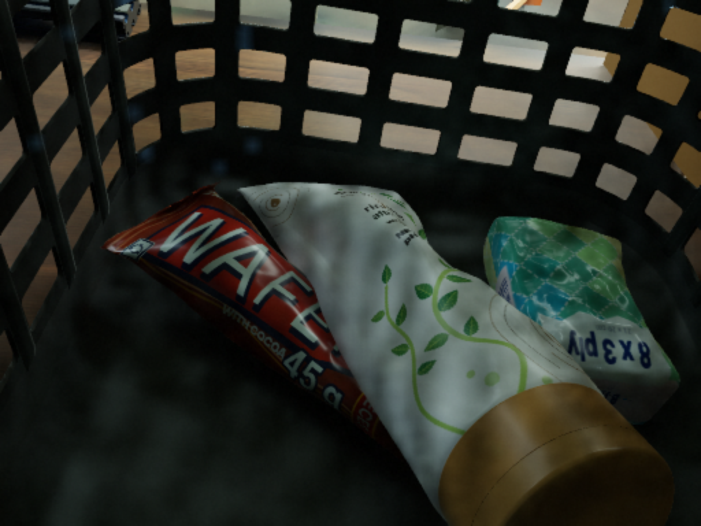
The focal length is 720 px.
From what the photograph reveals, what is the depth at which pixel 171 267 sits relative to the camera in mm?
231

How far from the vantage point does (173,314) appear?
25.5 centimetres

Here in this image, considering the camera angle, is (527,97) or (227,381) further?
(527,97)

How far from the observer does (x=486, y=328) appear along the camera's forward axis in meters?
0.176

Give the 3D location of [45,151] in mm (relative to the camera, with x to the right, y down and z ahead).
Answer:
(-90, -33, 213)

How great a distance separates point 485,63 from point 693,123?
86 millimetres

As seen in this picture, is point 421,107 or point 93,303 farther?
point 421,107

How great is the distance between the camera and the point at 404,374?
18.0 cm

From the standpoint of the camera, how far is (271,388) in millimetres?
236

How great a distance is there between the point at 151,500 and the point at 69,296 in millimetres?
77

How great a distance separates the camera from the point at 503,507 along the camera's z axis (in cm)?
14.3

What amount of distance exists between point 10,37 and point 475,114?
191mm

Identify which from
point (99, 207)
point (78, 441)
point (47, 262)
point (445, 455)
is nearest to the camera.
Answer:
point (445, 455)

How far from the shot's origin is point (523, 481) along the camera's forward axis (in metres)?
0.142

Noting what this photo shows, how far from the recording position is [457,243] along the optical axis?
311 mm

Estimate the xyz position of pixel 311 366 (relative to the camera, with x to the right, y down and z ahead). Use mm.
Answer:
(-12, 31, 216)

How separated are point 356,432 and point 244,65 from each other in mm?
315
